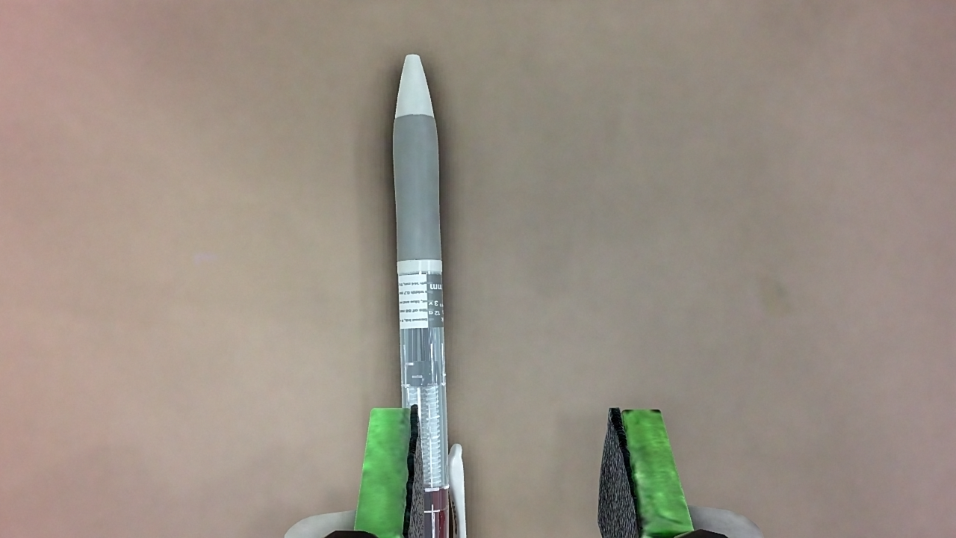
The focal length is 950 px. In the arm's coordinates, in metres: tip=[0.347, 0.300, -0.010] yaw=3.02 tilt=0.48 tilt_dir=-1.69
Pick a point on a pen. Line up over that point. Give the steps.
Pen: pixel (428, 308)
Spot straight below the gripper: (502, 429)
Error right in the picture ≈ -0.018 m
Error up in the picture ≈ 0.028 m
Picture right, in the arm's axes = (cos(yaw), sin(yaw)) = (cos(3.02), sin(3.02)) = (-0.993, 0.121)
Picture up, in the arm's axes = (-sin(yaw), cos(yaw)) = (-0.121, -0.993)
Move = error right × picture right + error up × picture up = -0.018 × (-0.993, 0.121) + 0.028 × (-0.121, -0.993) = (0.014, -0.030) m
Goal = tip + move = (0.347, 0.300) + (0.014, -0.030) = (0.361, 0.270) m
Distance to move = √(0.014² + (-0.030)²) = 0.033 m
Already lined up (within 0.02 m)? 0.033 ≥ 0.02, so no
